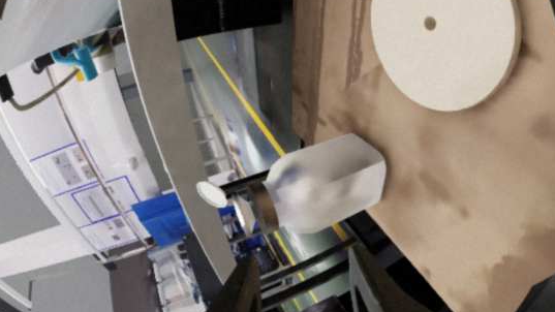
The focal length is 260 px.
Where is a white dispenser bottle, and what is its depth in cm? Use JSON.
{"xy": [317, 203], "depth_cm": 18.3}
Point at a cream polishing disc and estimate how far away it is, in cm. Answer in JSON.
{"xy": [448, 47], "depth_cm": 11.5}
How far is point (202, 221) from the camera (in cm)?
31.0
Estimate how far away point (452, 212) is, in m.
0.157
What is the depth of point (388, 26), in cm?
14.8
